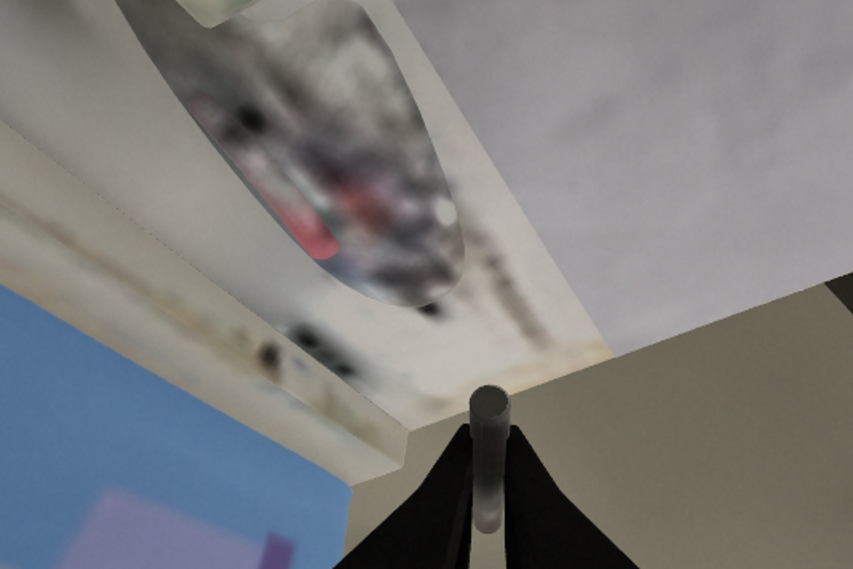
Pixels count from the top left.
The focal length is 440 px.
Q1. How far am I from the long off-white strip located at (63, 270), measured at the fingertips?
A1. 12.2 centimetres

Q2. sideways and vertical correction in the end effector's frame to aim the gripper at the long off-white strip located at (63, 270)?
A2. 11.5 centimetres to the left / 3.8 centimetres up

